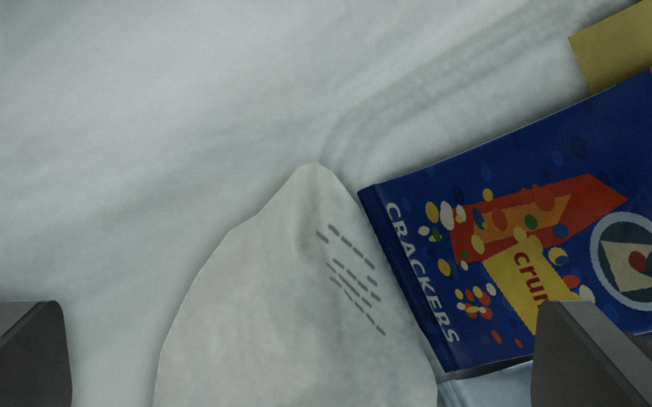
The distance separating the surface at (627, 63) from the fingertips is thirteen centimetres.
Counting only the direction the gripper points, the surface at (400, 155) is ahead of the jaw tips by eleven centimetres.
Along the gripper's pointing direction, the surface at (437, 107) lies ahead of the fingertips by eleven centimetres.
